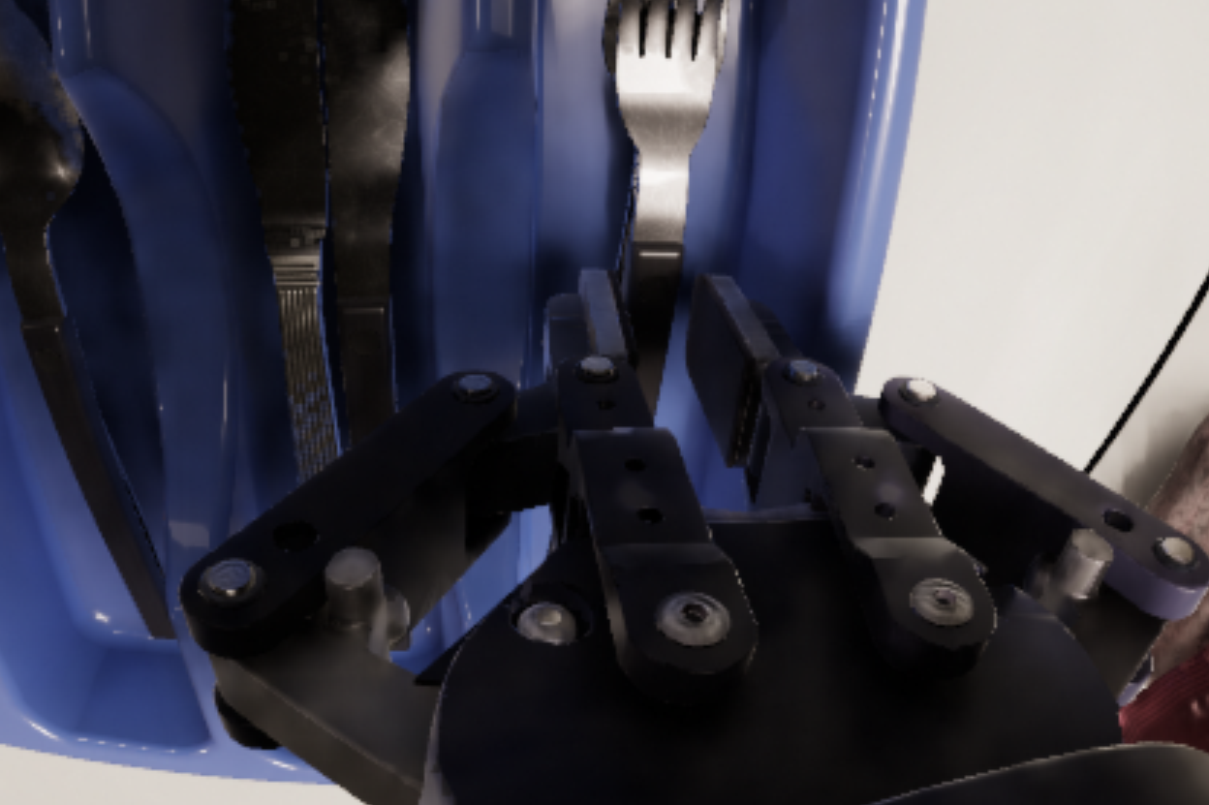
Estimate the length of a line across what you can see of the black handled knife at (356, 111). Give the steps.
Actual span ~ 1.7 cm
Opposite edges: (325, 111), (409, 111)
Apparent span = 409 - 325 = 84 px
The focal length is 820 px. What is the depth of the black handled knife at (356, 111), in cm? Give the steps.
Depth = focal length * actual span / apparent span = 820 * 1.7 / 84 = 16.6 cm
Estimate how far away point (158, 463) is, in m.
0.20
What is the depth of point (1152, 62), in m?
0.17
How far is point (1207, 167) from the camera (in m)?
0.18
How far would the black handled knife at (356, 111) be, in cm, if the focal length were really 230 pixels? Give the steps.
Depth = focal length * actual span / apparent span = 230 * 1.7 / 84 = 4.7 cm
